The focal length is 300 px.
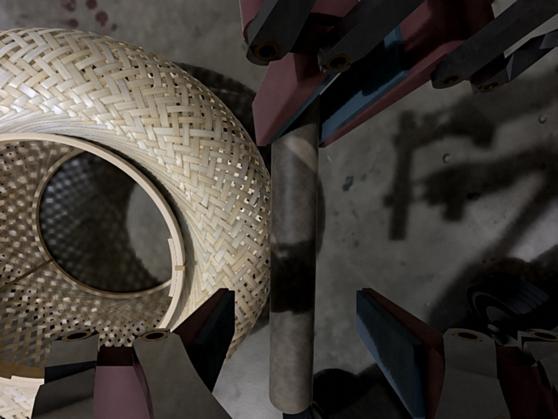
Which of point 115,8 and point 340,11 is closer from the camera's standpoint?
point 340,11

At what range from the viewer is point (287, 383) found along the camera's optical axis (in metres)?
0.15

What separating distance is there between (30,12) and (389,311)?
535 millimetres

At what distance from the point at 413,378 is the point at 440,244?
1.699 ft

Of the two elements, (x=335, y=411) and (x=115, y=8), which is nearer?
(x=115, y=8)

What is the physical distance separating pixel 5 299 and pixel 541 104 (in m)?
0.90

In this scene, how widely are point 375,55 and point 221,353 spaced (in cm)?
11.7

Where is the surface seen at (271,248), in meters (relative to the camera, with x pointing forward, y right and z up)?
(0.146, -0.004, -0.019)

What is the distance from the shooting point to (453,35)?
85mm

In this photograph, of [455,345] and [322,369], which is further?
[322,369]

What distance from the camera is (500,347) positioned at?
0.08 meters

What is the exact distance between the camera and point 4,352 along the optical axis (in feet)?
1.48

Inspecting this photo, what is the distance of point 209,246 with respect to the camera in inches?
11.54

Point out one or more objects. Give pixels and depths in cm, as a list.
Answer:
- stick [284, 341]: 14.8 cm
- large round bamboo basket [177, 158]: 27.6 cm

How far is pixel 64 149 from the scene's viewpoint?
0.42 meters

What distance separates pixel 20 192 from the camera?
1.369 ft

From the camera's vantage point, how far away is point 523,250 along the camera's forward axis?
0.56 m

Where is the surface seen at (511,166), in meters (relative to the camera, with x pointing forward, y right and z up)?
(0.529, 0.407, 0.076)
